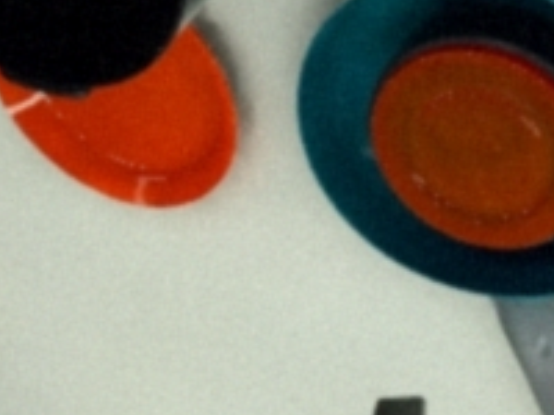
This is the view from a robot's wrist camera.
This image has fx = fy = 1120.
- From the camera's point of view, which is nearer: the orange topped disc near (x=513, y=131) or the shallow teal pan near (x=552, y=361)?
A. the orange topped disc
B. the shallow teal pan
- A
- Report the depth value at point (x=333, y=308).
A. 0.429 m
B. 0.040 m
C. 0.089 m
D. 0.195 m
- A
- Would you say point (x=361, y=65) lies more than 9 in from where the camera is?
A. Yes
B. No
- A
